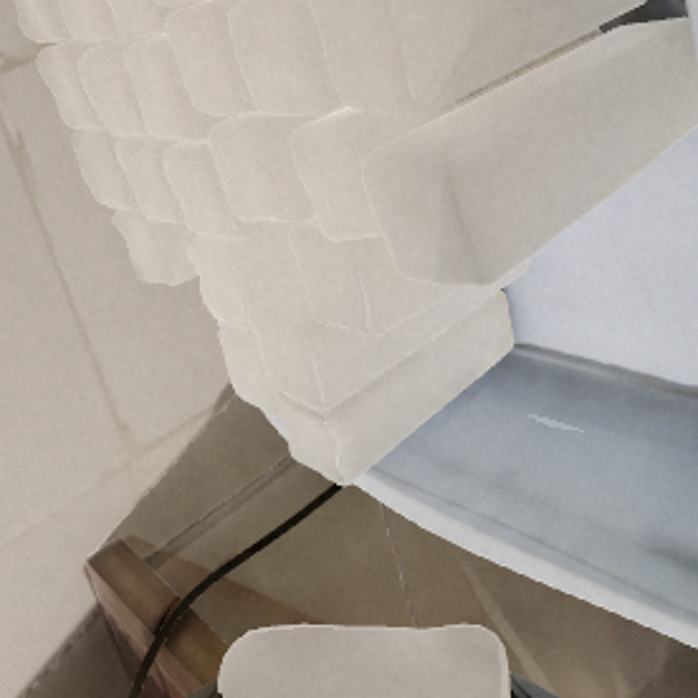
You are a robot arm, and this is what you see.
From where this photo was taken, how far away is the point at <373, 658>?
[1] 5.6 in [2] 8.8 in [3] 13.8 in
=> [1]
Of the point at <155, 74> and the ice bar at <623, 102>, which is a longer way from the camera?
[1] the point at <155, 74> [2] the ice bar at <623, 102>
=> [1]
need distance the ice bar at <623, 102> to the point at <481, 681>
[1] 8.0 in [2] 17.4 in
=> [1]
How far does the camera sit from the point at <481, 681>?
[1] 22.4 in [2] 5.6 in [3] 11.2 in
=> [2]
Tell me by how much the point at <264, 190> is farther from the camera than the point at <388, 170>.
[1] 1.2 in [2] 0.8 in [3] 3.0 in [4] 1.9 in
=> [3]
